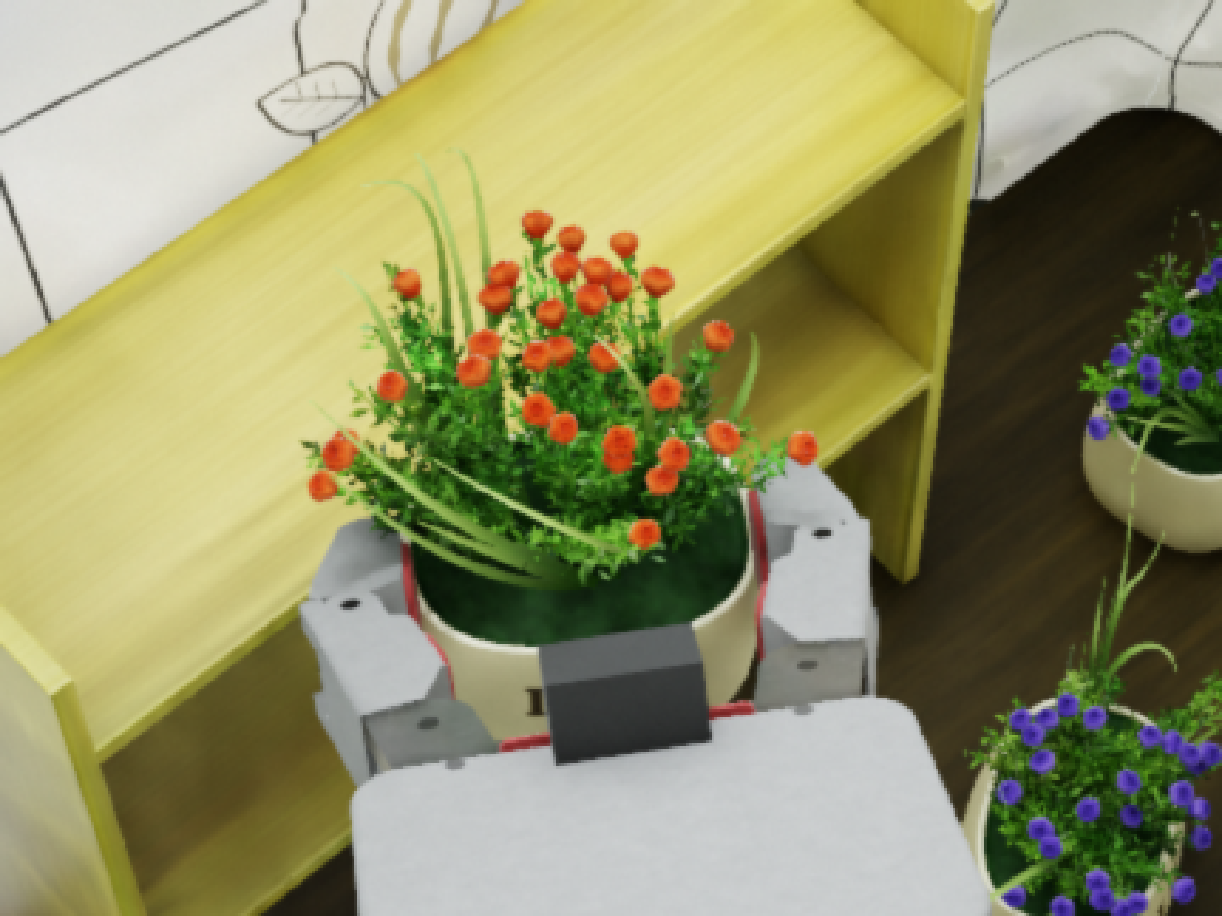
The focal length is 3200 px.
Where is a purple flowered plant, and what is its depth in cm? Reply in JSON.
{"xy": [1084, 872], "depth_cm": 124.2}
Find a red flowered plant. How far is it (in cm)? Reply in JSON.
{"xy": [545, 560], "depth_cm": 93.4}
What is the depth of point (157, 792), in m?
1.20
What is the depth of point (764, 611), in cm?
87.7
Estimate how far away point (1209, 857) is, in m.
1.39
